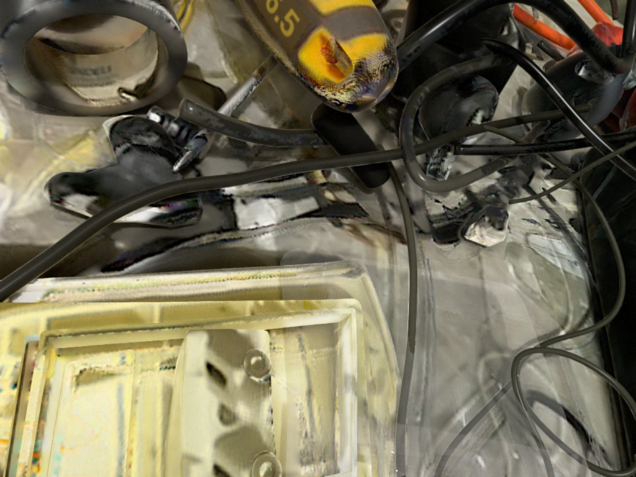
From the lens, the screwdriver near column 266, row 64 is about 15.3 cm away.
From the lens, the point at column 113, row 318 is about 10.3 cm away.
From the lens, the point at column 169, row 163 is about 12.6 cm away.
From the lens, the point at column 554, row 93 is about 16.6 cm away.
